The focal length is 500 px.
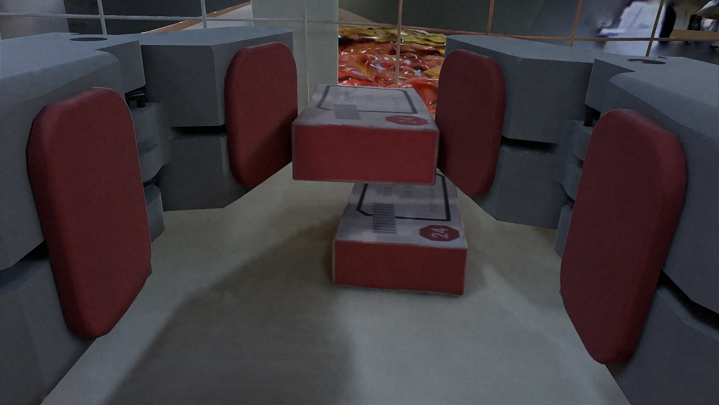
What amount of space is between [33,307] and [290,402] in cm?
5.6

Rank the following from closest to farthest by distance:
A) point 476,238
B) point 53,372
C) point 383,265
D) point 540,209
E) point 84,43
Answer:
point 53,372 → point 84,43 → point 540,209 → point 383,265 → point 476,238

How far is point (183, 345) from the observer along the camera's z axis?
11.3cm

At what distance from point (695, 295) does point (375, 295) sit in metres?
0.09

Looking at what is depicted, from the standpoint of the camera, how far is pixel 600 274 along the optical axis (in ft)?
0.21

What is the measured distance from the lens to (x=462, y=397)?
0.10 metres

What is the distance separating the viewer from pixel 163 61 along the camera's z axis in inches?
3.73

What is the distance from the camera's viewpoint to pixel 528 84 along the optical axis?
0.313 ft

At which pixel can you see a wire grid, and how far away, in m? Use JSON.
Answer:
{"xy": [19, 14], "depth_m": 0.309}

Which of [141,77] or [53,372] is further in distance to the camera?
[141,77]

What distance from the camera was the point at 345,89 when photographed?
17.3 centimetres

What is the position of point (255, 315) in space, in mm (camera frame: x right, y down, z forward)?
(-26, 28, 125)

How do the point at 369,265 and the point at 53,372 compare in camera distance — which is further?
the point at 369,265

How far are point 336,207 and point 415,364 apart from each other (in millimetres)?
92

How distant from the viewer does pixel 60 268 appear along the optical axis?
0.189 feet

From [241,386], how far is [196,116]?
0.181 ft

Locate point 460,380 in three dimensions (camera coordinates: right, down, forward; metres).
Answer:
(0.021, 0.037, 0.105)

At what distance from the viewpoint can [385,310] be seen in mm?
128
